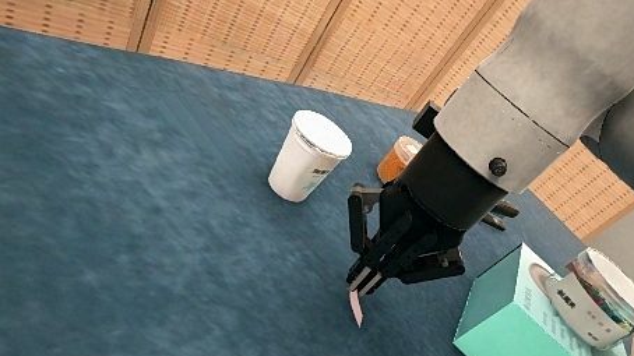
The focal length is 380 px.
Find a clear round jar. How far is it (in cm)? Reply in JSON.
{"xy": [596, 317], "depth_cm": 40.8}
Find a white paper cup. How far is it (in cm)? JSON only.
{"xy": [303, 158], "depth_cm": 40.6}
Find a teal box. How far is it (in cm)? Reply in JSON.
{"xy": [499, 334], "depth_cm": 41.7}
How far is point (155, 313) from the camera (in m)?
0.271
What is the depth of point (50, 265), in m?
0.252
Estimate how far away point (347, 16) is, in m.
1.215
